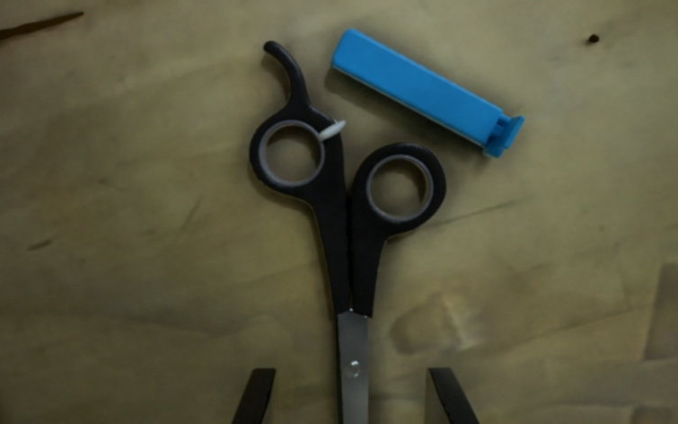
Query: The black scissors @ column 364, row 250 is how far from the camera? Answer in meters. Reply in plain English.
Result: That's 0.15 m.
Query: how far away is the small blue bag clip @ column 418, row 93 from the camera in this shot
Answer in meters. Reply in plain English.
Result: Roughly 0.14 m from the viewpoint.
Query: How far is the small blue bag clip @ column 418, row 93 to the black scissors @ column 364, row 250? Answer in meters. Reply in plain English.
Result: My estimate is 0.05 m.
Query: What's the depth of pixel column 74, row 103 in this frame? Answer in meters. Reply in plain English.
Result: 0.15 m.
Query: distance from camera to pixel column 294, row 252? Answer in meters. Reply in plain English.
Result: 0.16 m, roughly.
Query: How far would I have to move to get from pixel column 368, row 366 to pixel column 438, row 63 in a straight line? Answer in meters. Reply in plain English.
Result: 0.10 m
